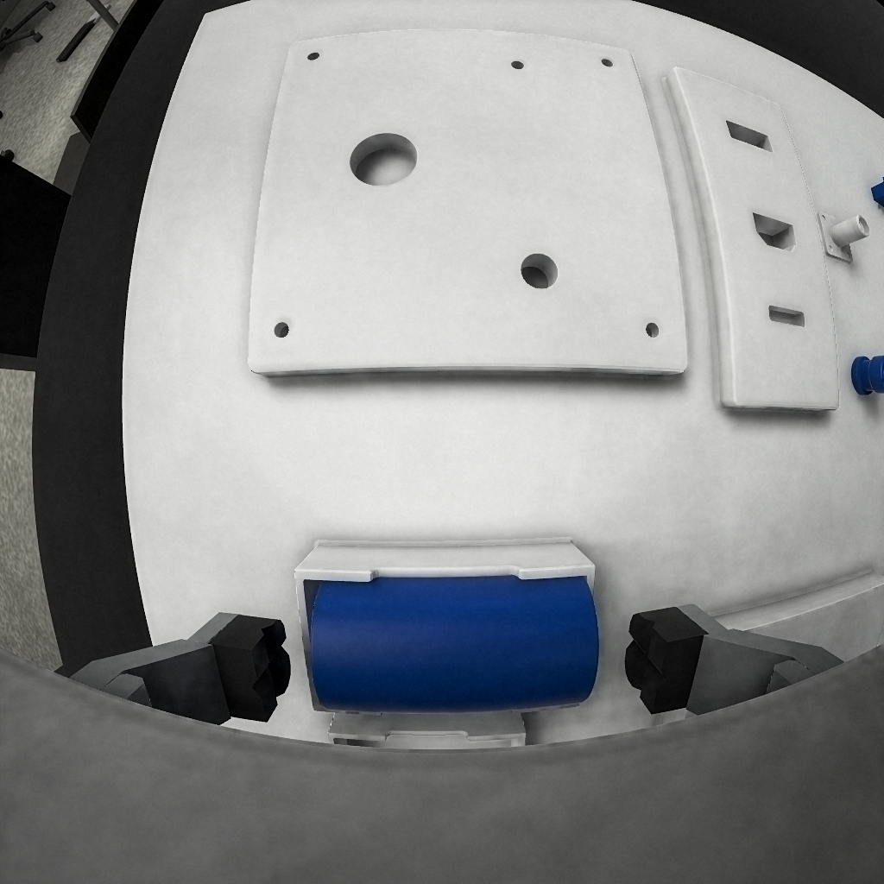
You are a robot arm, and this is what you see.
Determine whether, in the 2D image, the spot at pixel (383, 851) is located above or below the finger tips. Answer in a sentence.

In the 2D image, the spot at pixel (383, 851) is below the finger tips.

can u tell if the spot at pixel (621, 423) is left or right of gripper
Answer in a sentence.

To center on the spot at pixel (621, 423), the arm must translate right.

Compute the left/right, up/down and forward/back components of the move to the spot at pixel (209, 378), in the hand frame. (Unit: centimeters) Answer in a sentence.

The move that takes the tool tip to the spot at pixel (209, 378), in its own frame, is 6.6cm left, 6.1cm up and 2.1cm forward.

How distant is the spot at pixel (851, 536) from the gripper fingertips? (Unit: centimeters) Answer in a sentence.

The gap from the gripper tips to the spot at pixel (851, 536) is around 15.3cm.

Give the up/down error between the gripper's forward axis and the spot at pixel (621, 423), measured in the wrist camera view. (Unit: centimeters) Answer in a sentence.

The vertical component of the spot at pixel (621, 423)'s offset from the gripper axis, in the wrist image, is 4.9cm up.

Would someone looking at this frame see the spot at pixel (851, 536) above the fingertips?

Yes.

